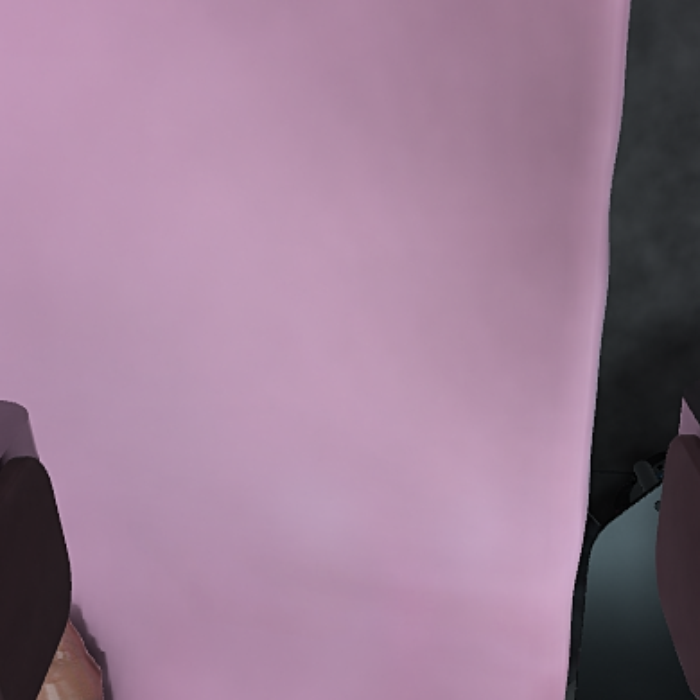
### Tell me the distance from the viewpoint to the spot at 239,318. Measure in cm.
Roughly 38.7 cm.

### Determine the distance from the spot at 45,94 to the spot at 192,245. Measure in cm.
Roughly 9.3 cm.

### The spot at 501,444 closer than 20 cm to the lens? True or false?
False.

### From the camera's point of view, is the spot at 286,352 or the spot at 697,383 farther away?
The spot at 286,352.

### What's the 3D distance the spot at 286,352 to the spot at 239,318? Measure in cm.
Roughly 2.7 cm.

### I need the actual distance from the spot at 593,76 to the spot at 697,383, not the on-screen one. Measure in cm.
Roughly 25.0 cm.

